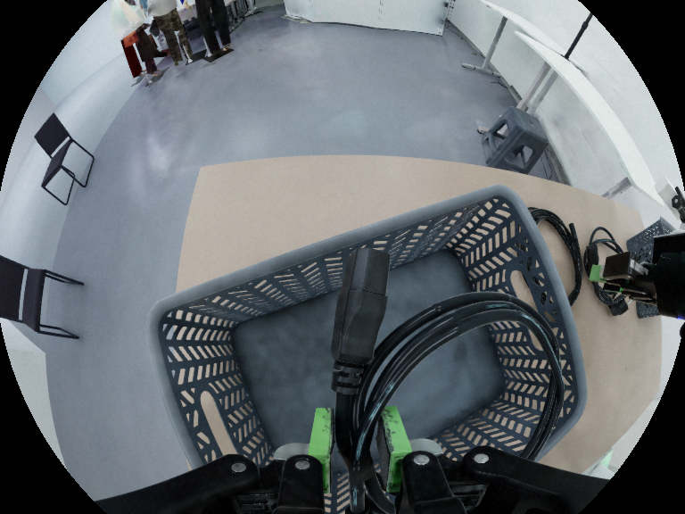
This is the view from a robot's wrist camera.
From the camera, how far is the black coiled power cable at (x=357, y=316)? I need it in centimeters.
9.1

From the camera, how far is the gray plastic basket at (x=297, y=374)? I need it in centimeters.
23.2

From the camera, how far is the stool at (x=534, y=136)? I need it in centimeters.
102.4

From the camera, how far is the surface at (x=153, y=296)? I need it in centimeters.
113.6

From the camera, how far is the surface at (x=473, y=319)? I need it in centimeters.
9.7

